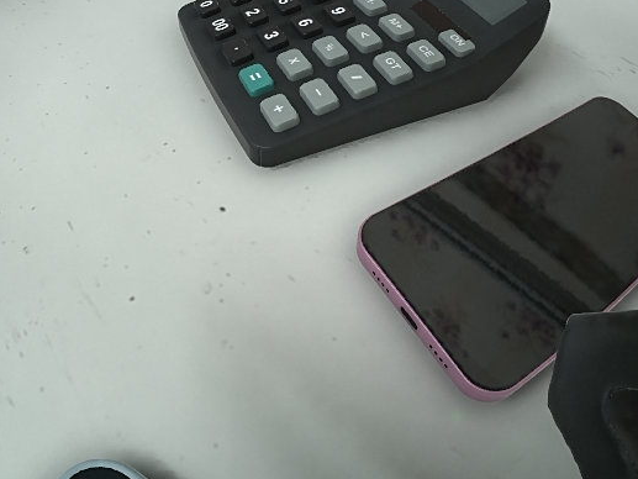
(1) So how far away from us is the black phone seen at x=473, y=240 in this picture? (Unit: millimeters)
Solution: 170 millimeters.
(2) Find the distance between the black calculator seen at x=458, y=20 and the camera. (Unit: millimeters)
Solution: 212 millimeters.
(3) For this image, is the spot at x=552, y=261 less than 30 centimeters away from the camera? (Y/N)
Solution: Y.
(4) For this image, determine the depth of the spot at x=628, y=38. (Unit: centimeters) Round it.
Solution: 27 centimeters.
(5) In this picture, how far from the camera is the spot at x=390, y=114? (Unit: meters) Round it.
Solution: 0.20 meters.
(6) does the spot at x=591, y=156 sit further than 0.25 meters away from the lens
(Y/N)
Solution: N.
